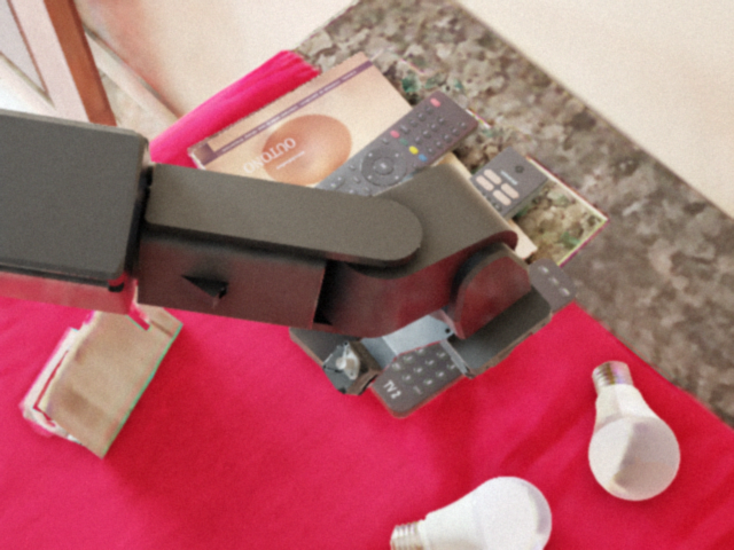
* **the spot at <458, 147>–the magazine at <190, 152> distance (centimeters):** 21.3
* **Euclidean the spot at <346, 143>–the white light bulb at <624, 449> (centimeters):** 33.9
* **the spot at <235, 53> → the spot at <297, 290> length (centimeters):** 91.9
* **camera range to the white light bulb at <624, 449> (centimeters):** 90.6
